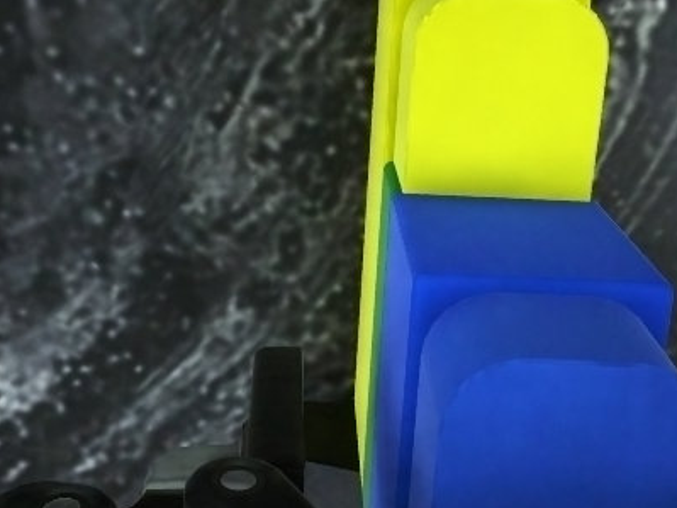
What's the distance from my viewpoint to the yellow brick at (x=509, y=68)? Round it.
Maybe 6 inches.
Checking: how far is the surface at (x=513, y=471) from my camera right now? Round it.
It's about 5 inches away.
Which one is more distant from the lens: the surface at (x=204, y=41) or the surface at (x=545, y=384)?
Looks like the surface at (x=204, y=41).
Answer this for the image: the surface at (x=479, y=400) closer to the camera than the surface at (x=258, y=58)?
Yes
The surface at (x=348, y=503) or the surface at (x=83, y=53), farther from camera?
That's the surface at (x=348, y=503).
